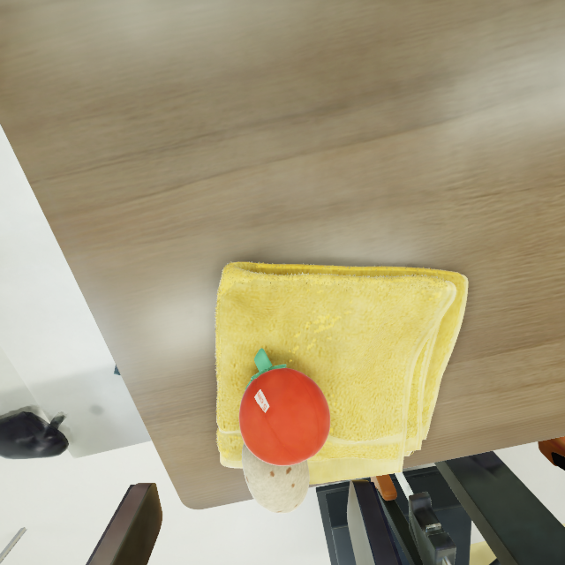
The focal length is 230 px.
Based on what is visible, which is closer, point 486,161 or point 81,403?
point 486,161

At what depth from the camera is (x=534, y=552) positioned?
26.0 cm

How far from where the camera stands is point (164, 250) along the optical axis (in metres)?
0.16

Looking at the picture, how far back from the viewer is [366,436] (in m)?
0.17

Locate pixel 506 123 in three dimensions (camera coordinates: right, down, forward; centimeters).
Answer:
(14.0, -10.0, 14.7)

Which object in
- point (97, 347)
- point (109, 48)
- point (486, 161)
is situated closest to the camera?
point (109, 48)

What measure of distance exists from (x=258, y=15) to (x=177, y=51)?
4.8 centimetres

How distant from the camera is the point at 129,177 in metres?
0.15

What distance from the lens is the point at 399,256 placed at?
167 millimetres

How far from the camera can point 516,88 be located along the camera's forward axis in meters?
0.14

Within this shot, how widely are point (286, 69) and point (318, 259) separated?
11.2cm

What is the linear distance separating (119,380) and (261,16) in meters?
1.22

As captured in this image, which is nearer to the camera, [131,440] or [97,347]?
[97,347]

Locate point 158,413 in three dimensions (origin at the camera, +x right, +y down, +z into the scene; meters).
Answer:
(-0.103, 0.109, 0.195)

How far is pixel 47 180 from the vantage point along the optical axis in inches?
5.71

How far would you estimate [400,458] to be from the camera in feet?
0.63

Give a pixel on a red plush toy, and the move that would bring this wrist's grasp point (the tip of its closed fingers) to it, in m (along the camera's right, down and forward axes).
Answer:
(274, 415), offset (0.006, -0.008, 0.029)

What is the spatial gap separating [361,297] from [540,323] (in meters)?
0.17
